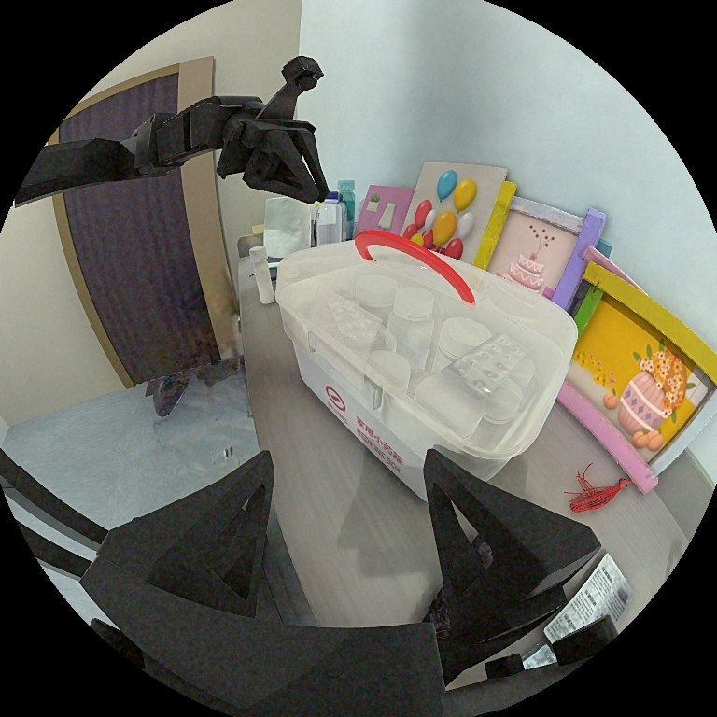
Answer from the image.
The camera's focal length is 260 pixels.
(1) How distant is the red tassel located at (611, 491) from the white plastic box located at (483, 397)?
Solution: roughly 0.230 m
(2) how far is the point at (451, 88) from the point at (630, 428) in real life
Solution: ~0.563 m
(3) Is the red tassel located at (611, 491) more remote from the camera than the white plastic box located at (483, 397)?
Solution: yep
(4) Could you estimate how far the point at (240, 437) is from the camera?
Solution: I'd say 1.289 m.
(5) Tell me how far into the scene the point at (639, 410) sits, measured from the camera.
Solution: I'd say 0.151 m.
